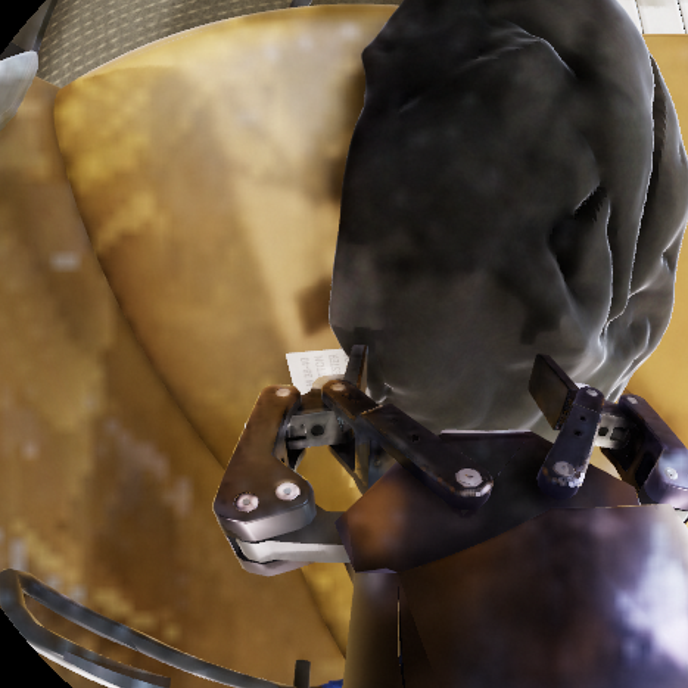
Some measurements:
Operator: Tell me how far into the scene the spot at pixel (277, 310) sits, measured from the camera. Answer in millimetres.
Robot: ~228 millimetres
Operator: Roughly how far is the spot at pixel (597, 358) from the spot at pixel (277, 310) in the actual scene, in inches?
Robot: ~8.8 inches
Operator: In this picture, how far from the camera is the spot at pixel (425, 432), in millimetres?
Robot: ~82 millimetres
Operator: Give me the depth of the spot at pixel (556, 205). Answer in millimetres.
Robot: ~134 millimetres
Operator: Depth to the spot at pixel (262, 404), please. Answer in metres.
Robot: ~0.103 metres
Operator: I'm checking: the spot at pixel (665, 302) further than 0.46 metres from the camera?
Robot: No
